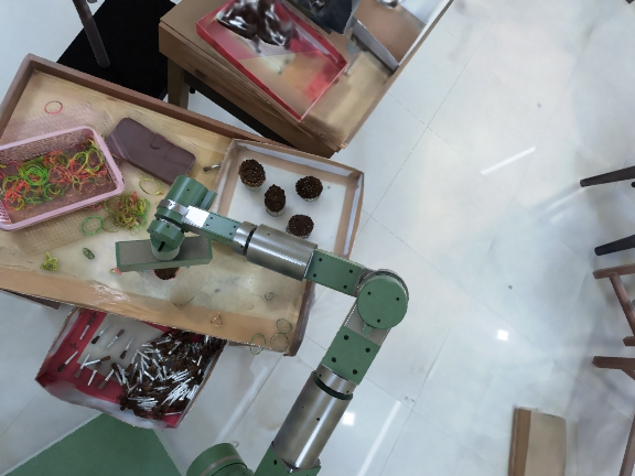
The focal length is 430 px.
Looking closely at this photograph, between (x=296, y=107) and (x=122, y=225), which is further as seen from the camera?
(x=296, y=107)

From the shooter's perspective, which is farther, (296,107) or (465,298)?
(465,298)

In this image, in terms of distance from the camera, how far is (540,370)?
6.922 feet

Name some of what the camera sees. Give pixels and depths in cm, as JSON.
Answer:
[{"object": "brown case", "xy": [124, 147], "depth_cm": 98.7}, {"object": "loose colourful rubber bands", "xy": [131, 219], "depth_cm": 97.3}, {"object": "pink plastic basket", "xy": [32, 218], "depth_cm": 86.9}, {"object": "flat cardboard box", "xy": [544, 456], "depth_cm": 192.7}, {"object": "red tray", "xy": [61, 353], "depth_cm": 108.2}]

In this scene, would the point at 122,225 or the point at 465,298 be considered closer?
the point at 122,225

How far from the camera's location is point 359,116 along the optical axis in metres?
1.20

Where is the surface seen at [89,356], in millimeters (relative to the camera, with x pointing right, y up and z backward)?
(-545, -286, -1098)

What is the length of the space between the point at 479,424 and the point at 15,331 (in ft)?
6.11

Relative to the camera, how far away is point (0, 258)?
0.89 meters

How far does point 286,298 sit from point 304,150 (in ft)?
1.43

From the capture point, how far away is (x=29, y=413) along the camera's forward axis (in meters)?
1.47

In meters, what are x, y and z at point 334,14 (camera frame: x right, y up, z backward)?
(0.047, 0.590, -1.147)

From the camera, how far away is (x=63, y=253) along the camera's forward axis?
0.93 meters

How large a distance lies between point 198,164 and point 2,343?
998 mm

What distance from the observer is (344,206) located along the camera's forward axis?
1092 mm

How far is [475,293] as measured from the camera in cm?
209.1

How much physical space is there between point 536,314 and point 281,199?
1.76m

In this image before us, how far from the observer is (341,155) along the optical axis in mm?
2028
